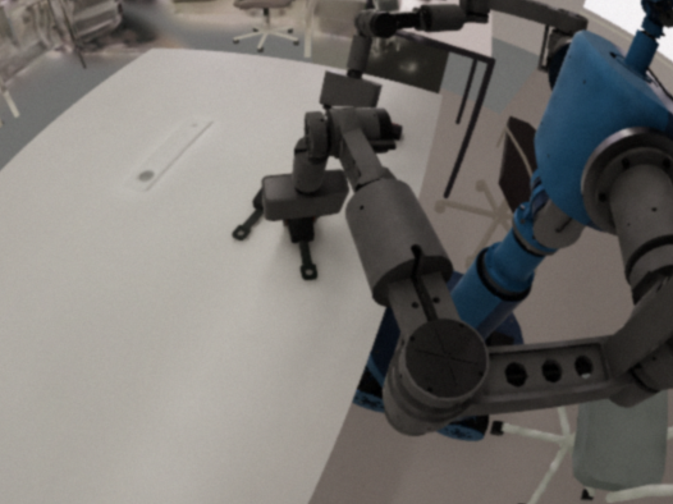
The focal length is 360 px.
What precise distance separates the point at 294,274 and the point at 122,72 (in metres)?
1.146

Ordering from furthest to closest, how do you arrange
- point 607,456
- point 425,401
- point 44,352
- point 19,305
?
point 607,456 → point 19,305 → point 44,352 → point 425,401

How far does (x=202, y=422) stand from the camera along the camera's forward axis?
47.8 cm

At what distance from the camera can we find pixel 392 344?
1.083 meters

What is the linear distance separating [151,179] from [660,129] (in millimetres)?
954

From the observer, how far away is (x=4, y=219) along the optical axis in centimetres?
65.4

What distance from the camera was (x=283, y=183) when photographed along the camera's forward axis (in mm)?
558

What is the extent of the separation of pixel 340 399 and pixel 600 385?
37.6 cm

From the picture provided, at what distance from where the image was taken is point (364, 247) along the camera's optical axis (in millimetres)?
302

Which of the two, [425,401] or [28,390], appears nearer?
[425,401]

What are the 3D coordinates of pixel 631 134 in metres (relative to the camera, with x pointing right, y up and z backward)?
(0.342, 0.133, -0.306)

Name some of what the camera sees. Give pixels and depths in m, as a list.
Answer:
- black seat belt buckle (306,234): 0.678 m

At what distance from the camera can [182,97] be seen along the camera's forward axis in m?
0.987

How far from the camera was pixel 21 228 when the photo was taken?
644 mm

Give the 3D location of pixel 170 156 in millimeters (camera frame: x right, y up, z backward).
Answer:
(-409, 243, -815)

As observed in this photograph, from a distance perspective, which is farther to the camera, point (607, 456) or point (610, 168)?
point (607, 456)

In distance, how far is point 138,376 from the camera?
503 millimetres

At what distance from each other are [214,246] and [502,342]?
930 millimetres
